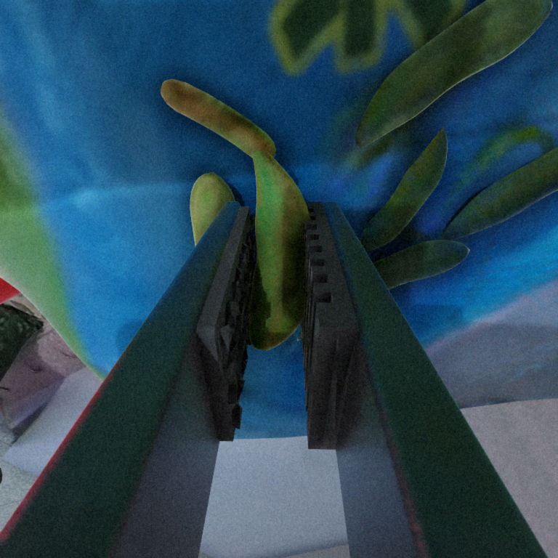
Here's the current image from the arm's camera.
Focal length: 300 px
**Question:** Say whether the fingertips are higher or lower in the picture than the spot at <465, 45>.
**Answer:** The fingertips are lower in the picture.

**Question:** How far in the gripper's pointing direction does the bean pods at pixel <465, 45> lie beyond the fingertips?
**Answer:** 2.0 centimeters ahead.

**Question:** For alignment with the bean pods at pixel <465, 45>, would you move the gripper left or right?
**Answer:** Pretty sure it's right.

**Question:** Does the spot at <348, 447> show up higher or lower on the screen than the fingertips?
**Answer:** In the photo, the spot at <348, 447> appears lower than the fingertips.

